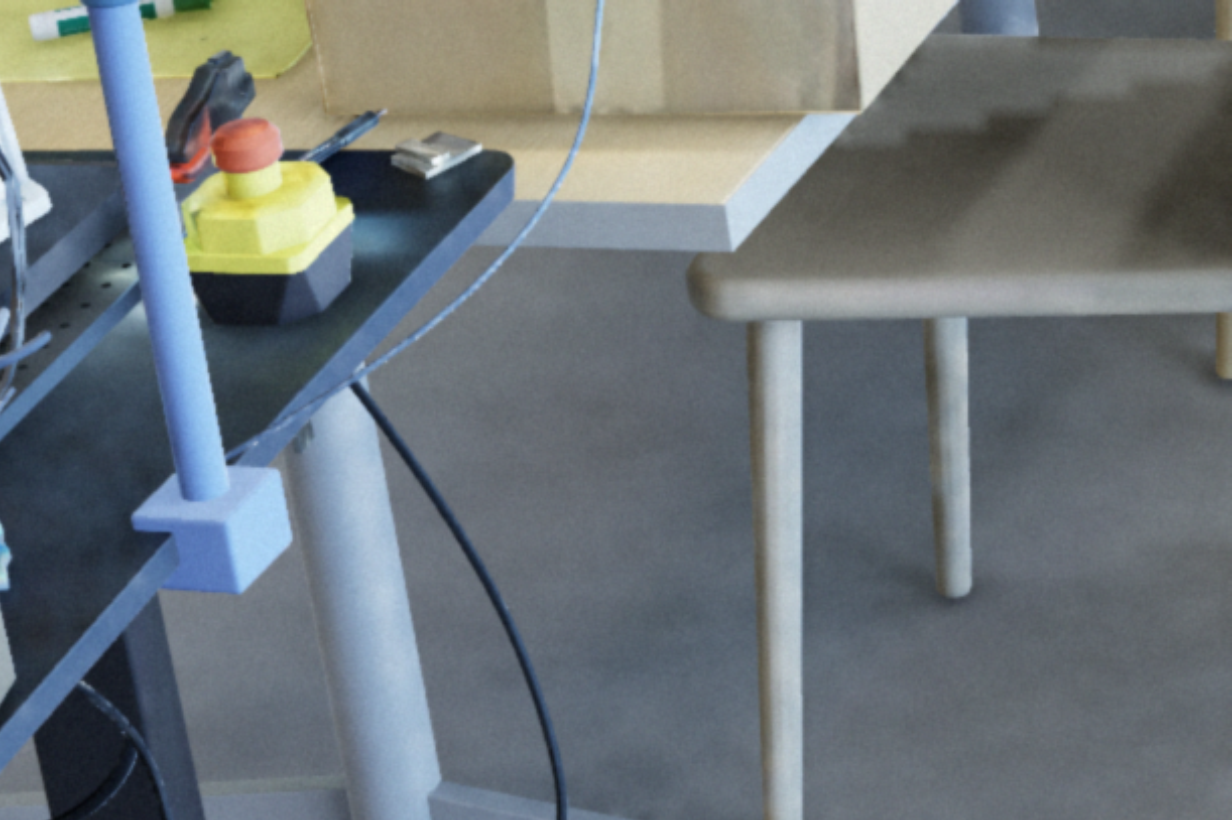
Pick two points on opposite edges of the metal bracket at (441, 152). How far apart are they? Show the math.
Actual span ≈ 4.8 cm
Endpoints: (395, 165), (477, 143)
Span in pixels = sqrt((477 - 395)^2 + (165 - 143)^2) = 85 px
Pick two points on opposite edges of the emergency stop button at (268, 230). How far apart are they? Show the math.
Actual span ≈ 10.9 cm
Endpoints: (268, 120), (268, 325)
Span in pixels = 325 - 120 = 205 px
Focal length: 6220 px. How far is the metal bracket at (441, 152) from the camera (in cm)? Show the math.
Depth = focal length * actual span / span in pixels = 6220 * 4.8 / 85 = 351.2 cm
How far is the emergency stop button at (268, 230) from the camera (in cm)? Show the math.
Depth = focal length * actual span / span in pixels = 6220 * 10.9 / 205 = 330.7 cm
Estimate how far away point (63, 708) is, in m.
3.62
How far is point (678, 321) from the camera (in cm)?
519.5
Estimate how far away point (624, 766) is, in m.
4.49
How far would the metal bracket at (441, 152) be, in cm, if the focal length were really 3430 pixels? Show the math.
Depth = focal length * actual span / span in pixels = 3430 * 4.8 / 85 = 193.7 cm
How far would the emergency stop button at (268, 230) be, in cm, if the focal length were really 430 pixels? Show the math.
Depth = focal length * actual span / span in pixels = 430 * 10.9 / 205 = 22.9 cm
